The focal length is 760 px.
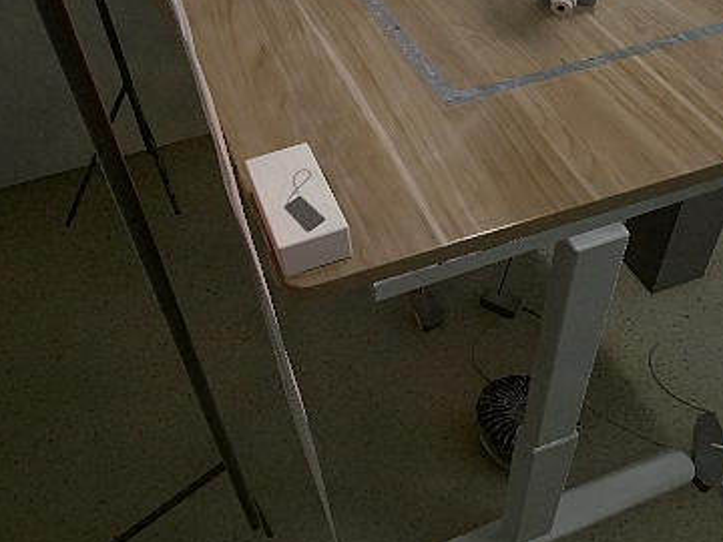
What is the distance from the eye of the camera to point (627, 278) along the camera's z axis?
6.040 feet

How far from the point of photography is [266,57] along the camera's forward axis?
101.4 cm

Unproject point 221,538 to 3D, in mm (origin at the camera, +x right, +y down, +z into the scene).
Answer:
(-271, 519, 1474)

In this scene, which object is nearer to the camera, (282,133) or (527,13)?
(282,133)

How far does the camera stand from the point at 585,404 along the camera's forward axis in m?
1.616

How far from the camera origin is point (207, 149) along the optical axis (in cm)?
227.2

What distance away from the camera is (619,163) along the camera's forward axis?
2.714 feet

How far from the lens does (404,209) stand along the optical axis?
2.629 feet

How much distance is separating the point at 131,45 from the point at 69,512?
48.40 inches

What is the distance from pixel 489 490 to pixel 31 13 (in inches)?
63.03

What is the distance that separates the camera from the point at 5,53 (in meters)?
1.951

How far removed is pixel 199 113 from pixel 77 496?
3.895 ft

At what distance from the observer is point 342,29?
104.8 centimetres

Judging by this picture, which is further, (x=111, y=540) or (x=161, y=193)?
(x=161, y=193)

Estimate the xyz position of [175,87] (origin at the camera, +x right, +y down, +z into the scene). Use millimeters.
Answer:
(-543, -537, 2181)

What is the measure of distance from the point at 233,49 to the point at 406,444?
0.905m

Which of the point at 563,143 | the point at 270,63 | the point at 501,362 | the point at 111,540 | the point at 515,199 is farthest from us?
the point at 501,362
